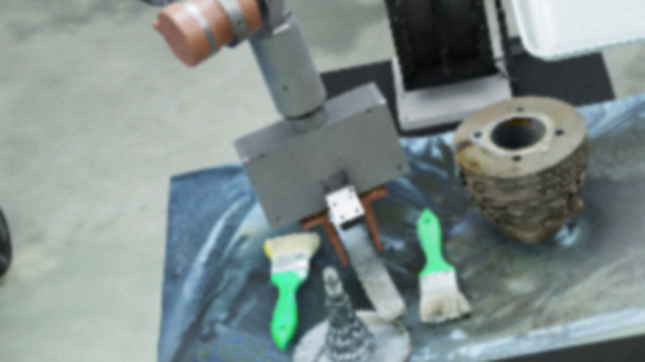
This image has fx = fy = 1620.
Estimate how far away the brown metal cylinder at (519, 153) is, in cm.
165.4
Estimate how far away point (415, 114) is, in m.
2.395
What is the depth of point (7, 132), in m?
3.306
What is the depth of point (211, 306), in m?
1.633
